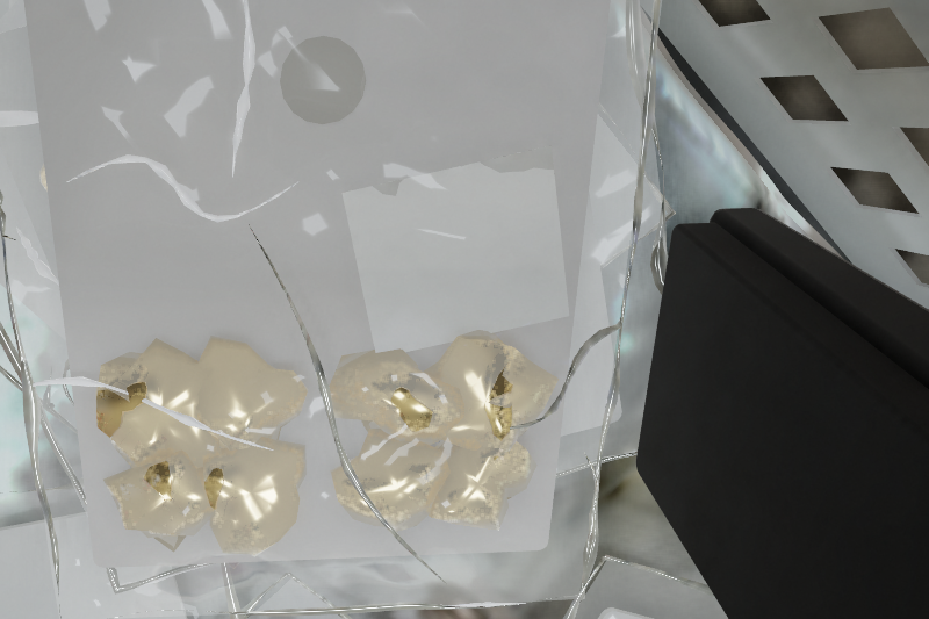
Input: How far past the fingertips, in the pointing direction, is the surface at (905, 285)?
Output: Approx. 3.4 centimeters
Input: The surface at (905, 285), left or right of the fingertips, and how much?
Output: 7.3 centimeters right
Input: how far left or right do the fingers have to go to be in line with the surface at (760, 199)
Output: 4.6 centimeters right
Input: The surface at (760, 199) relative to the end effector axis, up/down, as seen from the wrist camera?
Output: 0.6 centimeters up
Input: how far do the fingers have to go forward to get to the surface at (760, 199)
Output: Approx. 2.2 centimeters
